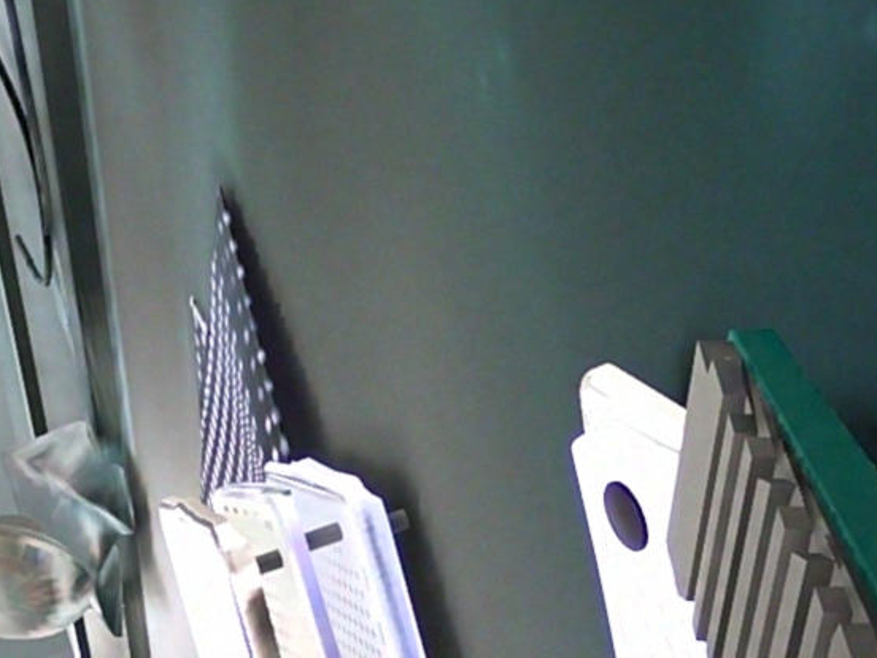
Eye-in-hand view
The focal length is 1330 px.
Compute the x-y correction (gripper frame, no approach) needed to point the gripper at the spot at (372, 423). 3.1 cm to the right, 18.9 cm down
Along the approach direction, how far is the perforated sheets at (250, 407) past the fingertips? Around 35.3 cm
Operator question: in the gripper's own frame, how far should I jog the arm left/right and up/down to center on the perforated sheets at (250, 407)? 1.3 cm to the left, 24.4 cm down
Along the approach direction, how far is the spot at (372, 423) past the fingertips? Around 26.6 cm
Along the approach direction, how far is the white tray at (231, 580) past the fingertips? Around 21.0 cm
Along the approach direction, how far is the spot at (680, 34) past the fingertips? Around 11.2 cm
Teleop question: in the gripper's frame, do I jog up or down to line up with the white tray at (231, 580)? Down
